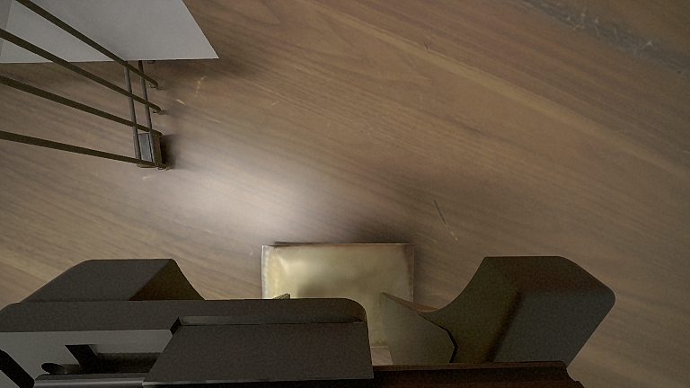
depth reading for the dark wire file holder at column 143, row 147	16.3 cm
viewer distance to point column 162, row 203	17.9 cm
point column 103, row 159 camera distance	17.8 cm
point column 645, row 357 z-depth	19.3 cm
range to point column 337, row 25	18.5 cm
the dark wire file holder at column 143, row 147 to point column 162, row 203 dist	4.4 cm
distance between point column 645, row 357 and point column 103, row 159	47.3 cm
